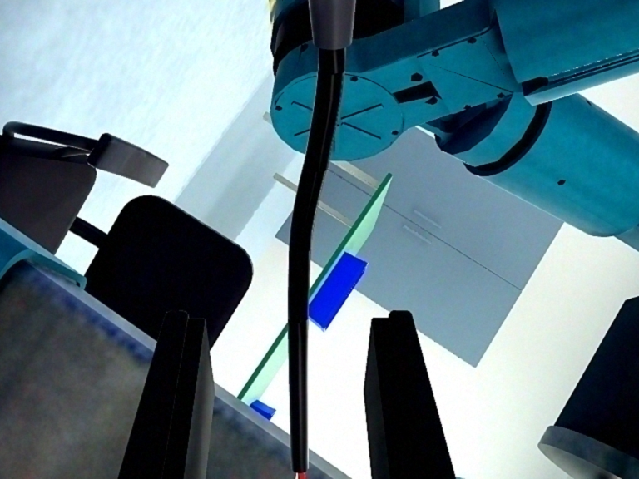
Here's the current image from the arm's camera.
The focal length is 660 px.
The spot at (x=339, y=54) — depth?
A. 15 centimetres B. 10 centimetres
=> B. 10 centimetres
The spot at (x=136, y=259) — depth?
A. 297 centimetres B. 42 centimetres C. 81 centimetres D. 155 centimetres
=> D. 155 centimetres
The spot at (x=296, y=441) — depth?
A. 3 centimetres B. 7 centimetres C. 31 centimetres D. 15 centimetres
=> D. 15 centimetres
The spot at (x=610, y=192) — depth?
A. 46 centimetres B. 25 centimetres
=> A. 46 centimetres
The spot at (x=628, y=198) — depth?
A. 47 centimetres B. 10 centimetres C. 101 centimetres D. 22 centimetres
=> A. 47 centimetres
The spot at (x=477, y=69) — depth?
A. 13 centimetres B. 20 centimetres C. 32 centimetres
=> C. 32 centimetres
